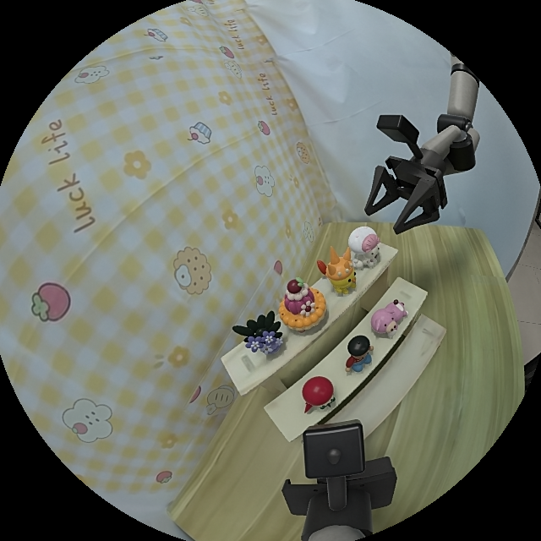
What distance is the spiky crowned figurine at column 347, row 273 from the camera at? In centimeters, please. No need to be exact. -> 22 centimetres.
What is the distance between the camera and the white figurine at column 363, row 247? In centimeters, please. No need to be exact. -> 24 centimetres.
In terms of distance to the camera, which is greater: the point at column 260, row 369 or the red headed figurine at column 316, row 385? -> The point at column 260, row 369.
